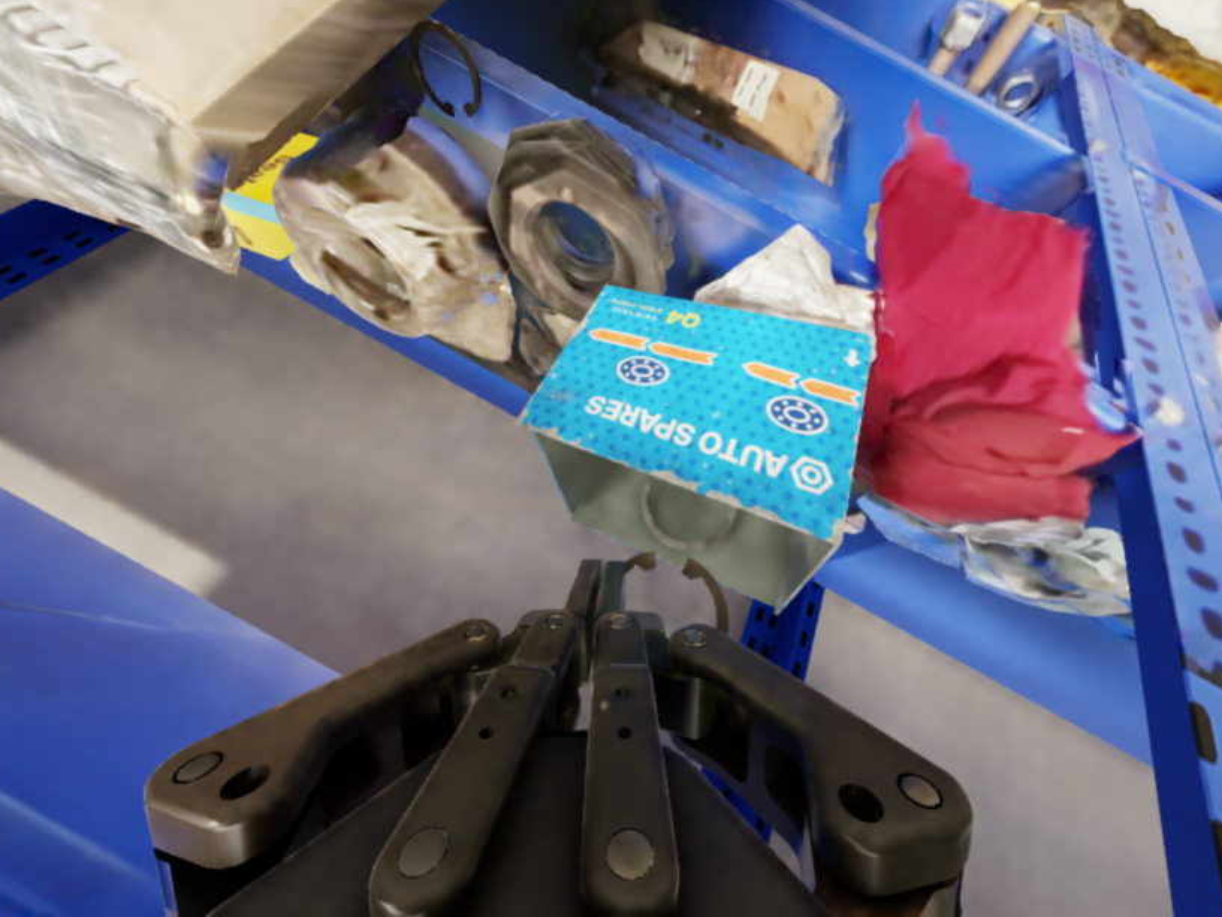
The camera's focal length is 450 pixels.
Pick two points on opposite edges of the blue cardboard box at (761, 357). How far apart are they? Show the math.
Real size ≈ 21.5 cm
Edges: (635, 547), (829, 255)
Size in pixels = √((829 − 635)² + (547 − 255)²) = 351 px
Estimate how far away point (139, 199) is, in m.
0.203
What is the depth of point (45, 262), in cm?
53.1
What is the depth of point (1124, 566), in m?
0.281
